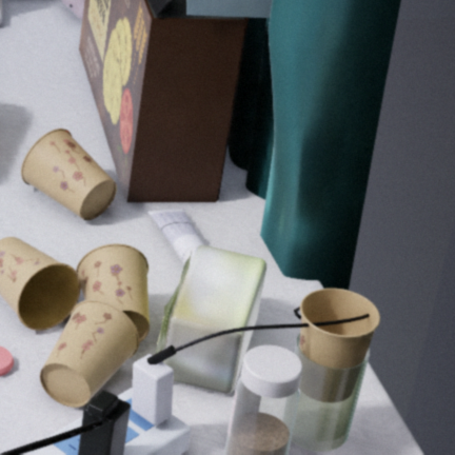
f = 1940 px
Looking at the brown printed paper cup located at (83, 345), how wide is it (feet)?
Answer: About 0.2 feet
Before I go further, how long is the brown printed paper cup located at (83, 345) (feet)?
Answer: About 0.3 feet
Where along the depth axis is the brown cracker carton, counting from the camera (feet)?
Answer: About 6.6 feet
